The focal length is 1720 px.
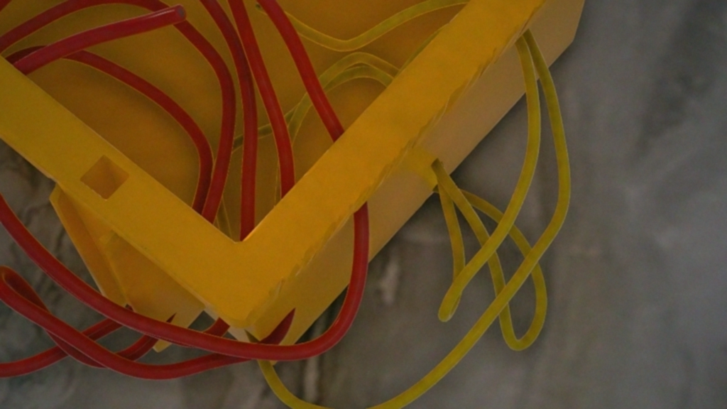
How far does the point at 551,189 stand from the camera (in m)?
0.369

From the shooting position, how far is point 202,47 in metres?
0.352

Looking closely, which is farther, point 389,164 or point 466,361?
point 466,361

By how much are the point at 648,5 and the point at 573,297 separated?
0.071 m

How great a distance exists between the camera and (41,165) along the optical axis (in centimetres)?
28.8

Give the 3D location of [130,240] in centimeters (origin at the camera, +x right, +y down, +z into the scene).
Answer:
(-3.8, 0.6, 28.5)

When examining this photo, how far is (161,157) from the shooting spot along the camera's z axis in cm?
37.0

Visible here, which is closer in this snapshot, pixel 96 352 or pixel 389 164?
pixel 389 164

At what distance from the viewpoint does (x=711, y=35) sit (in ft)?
1.252

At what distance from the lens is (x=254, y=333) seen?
0.332 m

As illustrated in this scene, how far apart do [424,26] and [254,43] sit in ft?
0.206

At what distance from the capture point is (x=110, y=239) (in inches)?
11.35

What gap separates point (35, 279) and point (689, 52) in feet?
0.493

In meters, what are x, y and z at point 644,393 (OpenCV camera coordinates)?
(0.058, 0.039, 0.353)

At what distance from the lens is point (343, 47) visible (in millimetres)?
346

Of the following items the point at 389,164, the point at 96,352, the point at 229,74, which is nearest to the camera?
the point at 389,164

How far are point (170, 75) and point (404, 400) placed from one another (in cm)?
10.1

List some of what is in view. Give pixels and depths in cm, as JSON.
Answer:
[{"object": "yellow cable", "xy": [445, 187], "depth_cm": 34.6}, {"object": "red cable", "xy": [223, 356], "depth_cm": 33.0}]
